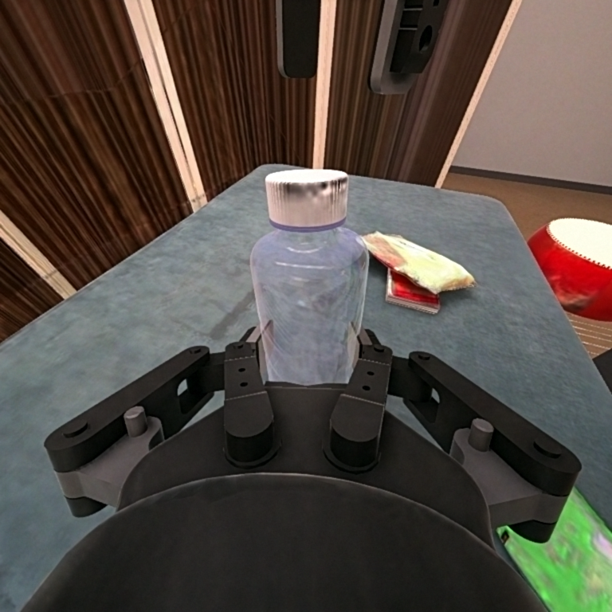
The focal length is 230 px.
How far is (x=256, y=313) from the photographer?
1.085 ft

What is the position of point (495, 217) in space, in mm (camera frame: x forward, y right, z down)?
(559, 451, -210)

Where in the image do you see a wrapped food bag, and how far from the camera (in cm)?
(419,261), 35.0 cm

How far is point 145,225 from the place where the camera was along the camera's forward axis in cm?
78.6

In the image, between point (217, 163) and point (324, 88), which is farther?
point (324, 88)

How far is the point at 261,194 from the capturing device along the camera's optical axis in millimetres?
602

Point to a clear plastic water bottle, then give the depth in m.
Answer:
(319,309), 0.091 m

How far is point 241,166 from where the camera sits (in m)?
0.79

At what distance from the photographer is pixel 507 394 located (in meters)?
0.26

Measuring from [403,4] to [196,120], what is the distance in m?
0.78

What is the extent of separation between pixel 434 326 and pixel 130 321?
0.41 m

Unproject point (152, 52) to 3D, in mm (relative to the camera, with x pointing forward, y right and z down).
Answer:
(538, -352, -581)

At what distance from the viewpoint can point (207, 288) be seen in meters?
0.36

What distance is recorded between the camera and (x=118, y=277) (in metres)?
0.37

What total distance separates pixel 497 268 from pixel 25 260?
1.19 meters

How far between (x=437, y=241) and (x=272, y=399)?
51.6 cm

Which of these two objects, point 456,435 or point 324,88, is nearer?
point 456,435

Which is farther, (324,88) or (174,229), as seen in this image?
(324,88)

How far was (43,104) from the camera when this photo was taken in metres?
0.52
